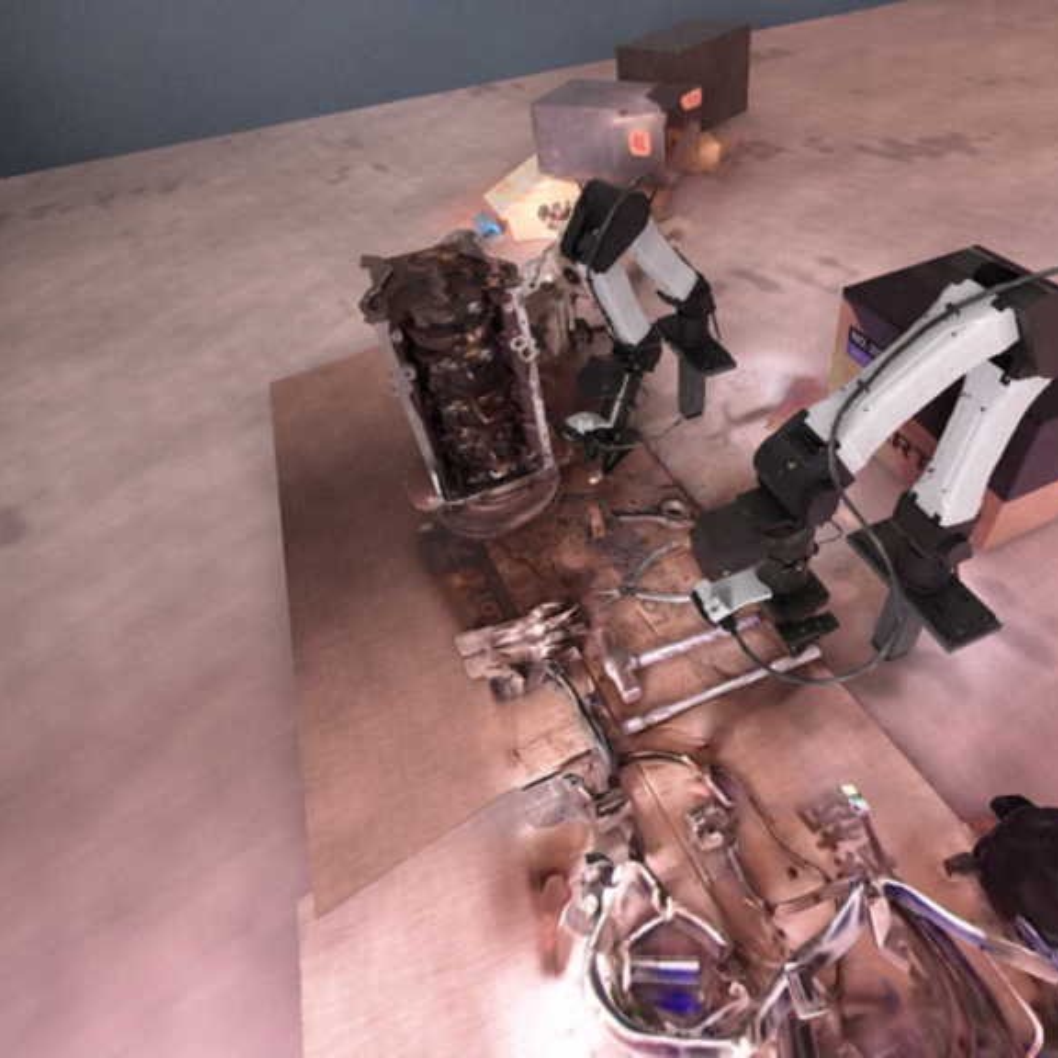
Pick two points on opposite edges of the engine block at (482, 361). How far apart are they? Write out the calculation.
Physical size: about 50.2 cm
Edge pixels: (454, 242), (523, 529)
Size in pixels = sqrt((523 - 454)^2 + (529 - 242)^2) = 295 px
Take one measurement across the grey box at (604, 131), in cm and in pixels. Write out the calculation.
Physical size: about 59.4 cm
Edge pixels: (532, 127), (699, 137)
Size in pixels = sqrt((699 - 532)^2 + (137 - 127)^2) = 167 px
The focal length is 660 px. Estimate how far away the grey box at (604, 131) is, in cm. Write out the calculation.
Distance from the camera = focal length * physical size / size in pixels = 660 * 59.4 / 167 = 234.8 cm
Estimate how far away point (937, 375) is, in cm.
57.7
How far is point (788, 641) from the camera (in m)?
0.707
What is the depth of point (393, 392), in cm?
102.0
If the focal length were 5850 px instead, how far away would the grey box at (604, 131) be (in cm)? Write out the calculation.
Distance from the camera = focal length * physical size / size in pixels = 5850 * 59.4 / 167 = 2080.8 cm
